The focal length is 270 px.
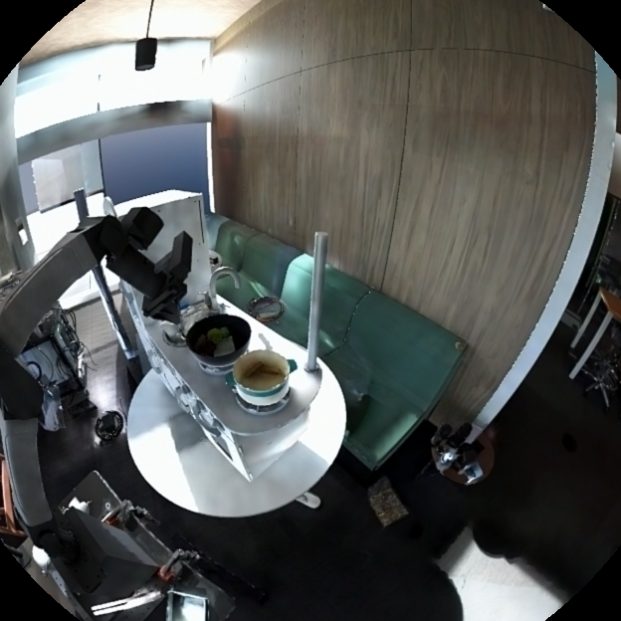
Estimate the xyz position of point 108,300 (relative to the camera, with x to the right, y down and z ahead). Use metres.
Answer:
(-1.637, -0.088, 1.731)

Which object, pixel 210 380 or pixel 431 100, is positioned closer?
pixel 210 380

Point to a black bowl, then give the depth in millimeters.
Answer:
(241, 325), 703 millimeters

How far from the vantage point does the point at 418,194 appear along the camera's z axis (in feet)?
4.36

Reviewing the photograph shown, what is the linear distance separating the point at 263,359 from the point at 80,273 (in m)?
0.44

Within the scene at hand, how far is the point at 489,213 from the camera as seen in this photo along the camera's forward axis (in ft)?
3.45

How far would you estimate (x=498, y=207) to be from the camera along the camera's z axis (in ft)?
3.29

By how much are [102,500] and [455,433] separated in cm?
172.6

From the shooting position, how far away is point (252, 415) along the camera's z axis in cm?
54.9

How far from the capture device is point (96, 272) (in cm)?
156.7

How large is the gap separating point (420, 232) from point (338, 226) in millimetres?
681

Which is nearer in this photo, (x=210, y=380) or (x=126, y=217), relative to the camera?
(x=126, y=217)

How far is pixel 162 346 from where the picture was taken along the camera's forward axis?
70.7 cm

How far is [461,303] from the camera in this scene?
135.2 centimetres

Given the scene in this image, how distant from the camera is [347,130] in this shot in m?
1.50

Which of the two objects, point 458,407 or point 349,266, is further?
point 349,266

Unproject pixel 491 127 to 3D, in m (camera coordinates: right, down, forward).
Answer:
(0.860, -0.875, 0.849)

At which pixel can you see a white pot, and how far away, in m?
(261, 386), 0.585 m

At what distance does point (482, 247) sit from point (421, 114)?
0.80 metres
